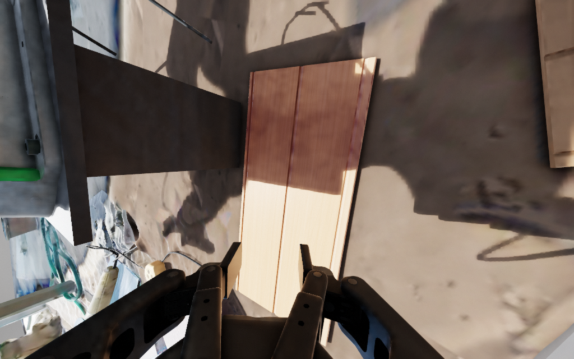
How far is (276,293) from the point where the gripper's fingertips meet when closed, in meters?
0.271

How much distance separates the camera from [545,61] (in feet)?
0.571

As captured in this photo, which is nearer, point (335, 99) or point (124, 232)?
point (335, 99)

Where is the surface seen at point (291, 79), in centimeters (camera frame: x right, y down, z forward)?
(0.8, -16.3, 30.9)

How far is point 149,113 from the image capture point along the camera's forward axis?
0.799ft

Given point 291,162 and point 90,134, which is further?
point 291,162

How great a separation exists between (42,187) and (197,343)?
220 millimetres

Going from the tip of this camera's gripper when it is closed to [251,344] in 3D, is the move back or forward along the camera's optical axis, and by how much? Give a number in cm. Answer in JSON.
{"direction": "back", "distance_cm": 8.8}

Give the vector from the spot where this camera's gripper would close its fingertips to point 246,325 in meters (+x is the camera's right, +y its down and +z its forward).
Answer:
(-0.003, -0.002, -0.080)

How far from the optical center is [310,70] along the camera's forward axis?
0.956ft

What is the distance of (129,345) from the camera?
8.1 cm

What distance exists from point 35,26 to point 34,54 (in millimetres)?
23

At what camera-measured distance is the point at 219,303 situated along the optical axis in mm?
80

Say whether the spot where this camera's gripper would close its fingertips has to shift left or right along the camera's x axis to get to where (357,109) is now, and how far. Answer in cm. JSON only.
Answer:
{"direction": "right", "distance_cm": 11.2}

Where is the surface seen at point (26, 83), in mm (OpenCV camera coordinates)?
(-212, -78, 154)

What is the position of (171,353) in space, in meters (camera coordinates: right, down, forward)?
(-0.039, 0.059, 0.064)

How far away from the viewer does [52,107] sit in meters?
0.154

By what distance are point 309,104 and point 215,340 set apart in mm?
297

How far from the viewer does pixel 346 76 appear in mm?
266

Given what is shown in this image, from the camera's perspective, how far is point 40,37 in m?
0.151

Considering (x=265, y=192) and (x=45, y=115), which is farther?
(x=265, y=192)

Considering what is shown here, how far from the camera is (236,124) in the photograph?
0.374 m

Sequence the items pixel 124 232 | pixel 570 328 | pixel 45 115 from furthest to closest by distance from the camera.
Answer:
pixel 124 232, pixel 570 328, pixel 45 115

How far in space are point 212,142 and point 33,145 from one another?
0.645 ft

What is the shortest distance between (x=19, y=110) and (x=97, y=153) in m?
0.060

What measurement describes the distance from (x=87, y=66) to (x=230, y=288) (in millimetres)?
257

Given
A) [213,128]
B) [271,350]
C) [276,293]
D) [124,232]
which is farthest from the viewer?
[124,232]
